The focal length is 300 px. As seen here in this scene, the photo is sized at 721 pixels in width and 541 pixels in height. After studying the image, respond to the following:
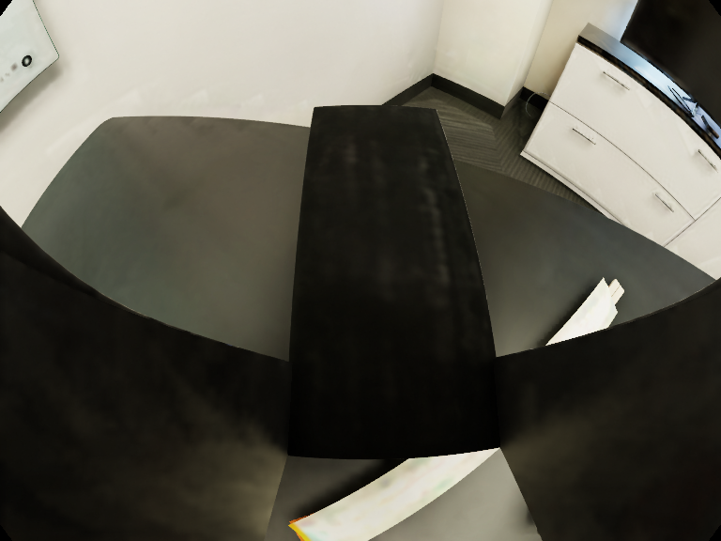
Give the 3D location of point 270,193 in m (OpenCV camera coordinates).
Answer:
(-0.050, -0.043, 0.160)

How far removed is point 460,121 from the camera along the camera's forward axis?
1.464m

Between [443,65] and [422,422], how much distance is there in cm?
191.1

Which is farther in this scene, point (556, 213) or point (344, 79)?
point (344, 79)

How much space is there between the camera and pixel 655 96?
63.1 cm

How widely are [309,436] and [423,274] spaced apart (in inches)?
1.99

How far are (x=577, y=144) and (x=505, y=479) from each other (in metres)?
1.517

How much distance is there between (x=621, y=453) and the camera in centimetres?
2.5

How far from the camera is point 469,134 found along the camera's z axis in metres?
1.413

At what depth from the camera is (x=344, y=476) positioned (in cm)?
9.8

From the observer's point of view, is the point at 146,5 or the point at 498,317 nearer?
the point at 498,317

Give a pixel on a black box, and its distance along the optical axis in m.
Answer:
[390,180], 0.096 m

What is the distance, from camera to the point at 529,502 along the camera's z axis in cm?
4.3

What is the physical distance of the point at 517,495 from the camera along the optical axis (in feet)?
0.297

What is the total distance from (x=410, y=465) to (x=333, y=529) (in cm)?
3.9

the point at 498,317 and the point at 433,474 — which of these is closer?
the point at 433,474

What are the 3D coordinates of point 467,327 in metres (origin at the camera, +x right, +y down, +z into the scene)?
(0.028, 0.015, 0.074)

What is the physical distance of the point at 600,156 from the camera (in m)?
1.021
